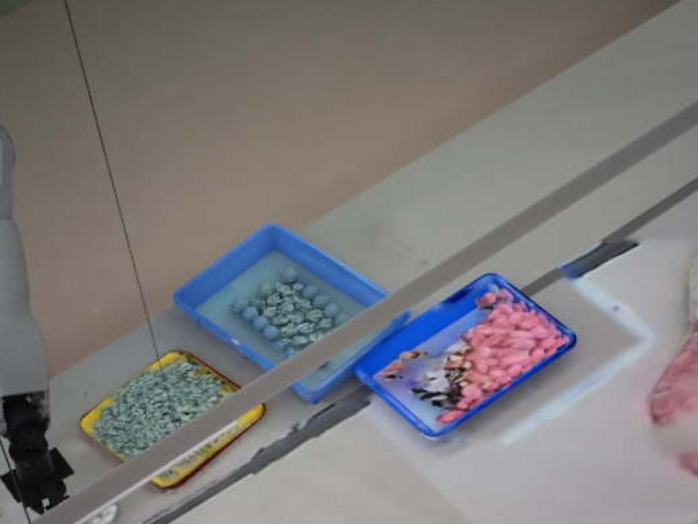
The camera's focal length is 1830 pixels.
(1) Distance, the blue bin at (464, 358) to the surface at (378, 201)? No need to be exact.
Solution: 0.5m
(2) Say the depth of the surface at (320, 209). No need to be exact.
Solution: 4.7m
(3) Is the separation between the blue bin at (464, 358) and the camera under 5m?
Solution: yes
